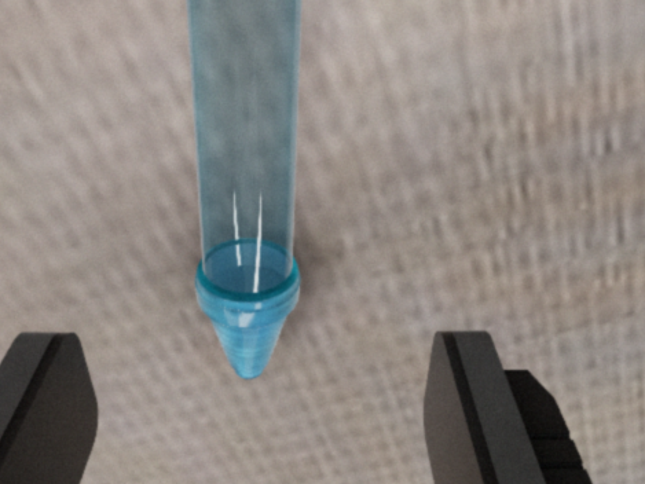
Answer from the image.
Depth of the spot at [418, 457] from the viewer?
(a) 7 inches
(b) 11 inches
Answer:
b
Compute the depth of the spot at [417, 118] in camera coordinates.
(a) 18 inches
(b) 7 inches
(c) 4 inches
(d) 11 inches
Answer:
b
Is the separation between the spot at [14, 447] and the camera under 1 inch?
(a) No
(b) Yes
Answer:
a
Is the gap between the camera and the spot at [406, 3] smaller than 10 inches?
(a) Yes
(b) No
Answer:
a
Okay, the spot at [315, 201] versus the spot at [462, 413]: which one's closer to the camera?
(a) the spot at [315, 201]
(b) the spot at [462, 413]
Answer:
b
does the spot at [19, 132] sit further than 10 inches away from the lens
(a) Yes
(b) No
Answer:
b
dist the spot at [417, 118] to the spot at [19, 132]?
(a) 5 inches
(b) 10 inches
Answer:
a
